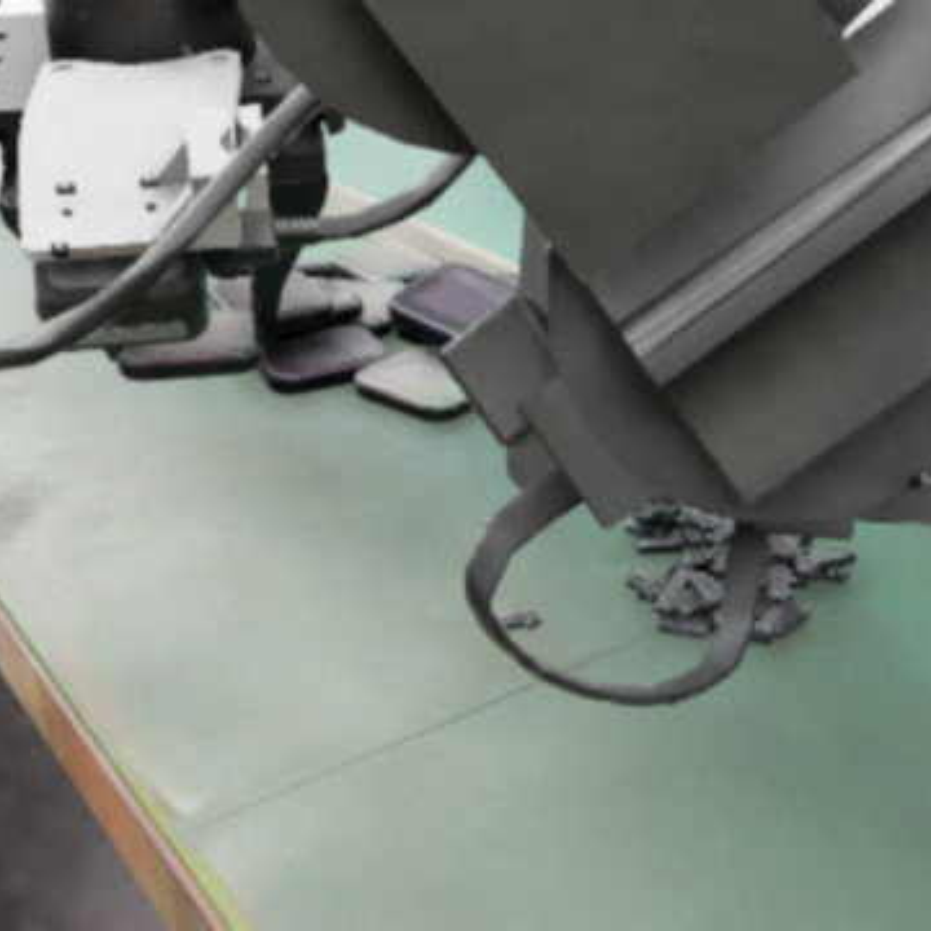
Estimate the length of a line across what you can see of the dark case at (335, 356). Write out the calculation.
True size ~ 4.5 cm
Opposite edges: (258, 376), (382, 345)
Apparent size = sqrt((382 - 258)**2 + (376 - 345)**2) = 128 px
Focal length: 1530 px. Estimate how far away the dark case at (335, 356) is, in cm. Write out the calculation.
Distance from the camera = focal length * true size / apparent size = 1530 * 4.5 / 128 = 53.8 cm
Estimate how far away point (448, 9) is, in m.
0.148
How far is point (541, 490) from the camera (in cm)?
22.3
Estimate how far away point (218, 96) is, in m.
0.387
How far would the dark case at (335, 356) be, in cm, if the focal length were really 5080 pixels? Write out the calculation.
Distance from the camera = focal length * true size / apparent size = 5080 * 4.5 / 128 = 178.6 cm
